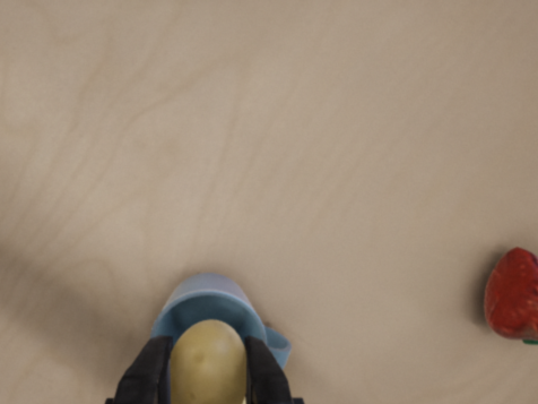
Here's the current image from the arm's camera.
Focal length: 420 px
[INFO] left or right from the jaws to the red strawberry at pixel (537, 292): right
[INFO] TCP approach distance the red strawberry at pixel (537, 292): 2.2 cm
